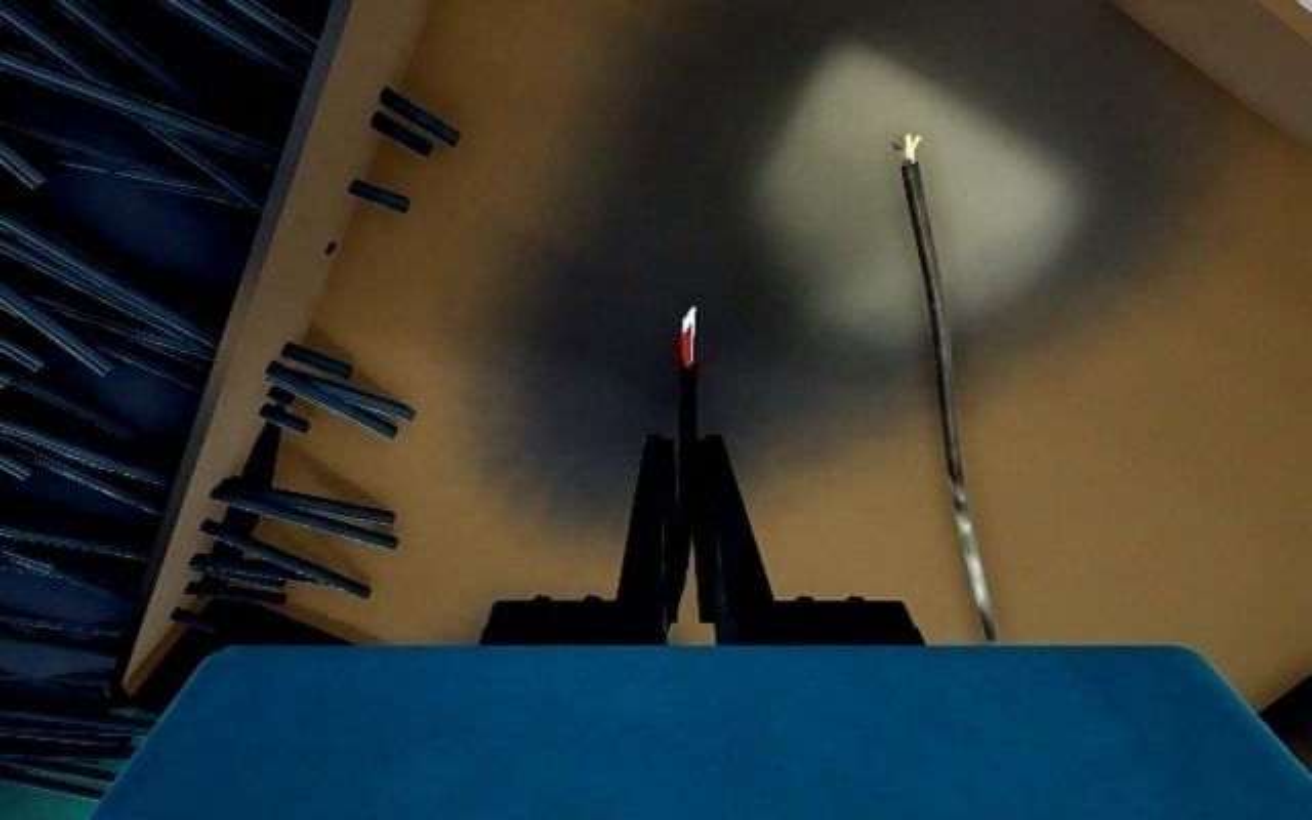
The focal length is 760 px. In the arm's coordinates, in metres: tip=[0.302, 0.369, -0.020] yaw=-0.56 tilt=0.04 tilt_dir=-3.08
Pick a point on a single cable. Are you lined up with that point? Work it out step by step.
Single cable: at (956, 468)
Going straight down, the gripper lands at: (682, 413)
Gap right in the picture ≈ 0.080 m
Gap up in the picture ≈ -0.014 m
Picture right, in the arm's axes = (cos(yaw), sin(yaw)) = (cos(-0.56), sin(-0.56)) = (0.847, -0.531)
Picture up, in the arm's axes = (-sin(yaw), cos(yaw)) = (0.531, 0.847)
Move = gap right × picture right + gap up × picture up = 0.080 × (0.847, -0.531) + (-0.014) × (0.531, 0.847) = (0.060, -0.054) m
New position = tip + move = (0.302, 0.369) + (0.060, -0.054) = (0.362, 0.315) m
Distance to move = √(0.060² + (-0.054)²) = 0.081 m
Lined up (within 0.02 m)? 0.081 ≥ 0.02, so no
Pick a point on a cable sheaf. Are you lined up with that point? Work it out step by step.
Cable sheaf: at (128, 577)
Going straight down, the gripper lands at: (682, 413)
Gap right in the picture ≈ -0.154 m
Gap up in the picture ≈ -0.038 m
Picture right, in the arm's axes = (cos(yaw), sin(yaw)) = (cos(-0.56), sin(-0.56)) = (0.847, -0.531)
Picture up, in the arm's axes = (-sin(yaw), cos(yaw)) = (0.531, 0.847)
Move = gap right × picture right + gap up × picture up = -0.154 × (0.847, -0.531) + (-0.038) × (0.531, 0.847) = (-0.151, 0.050) m
New position = tip + move = (0.302, 0.369) + (-0.151, 0.050) = (0.151, 0.419) m
Distance to move = √((-0.151)² + 0.050²) = 0.159 m
Lined up (within 0.02 m)? 0.159 ≥ 0.02, so no
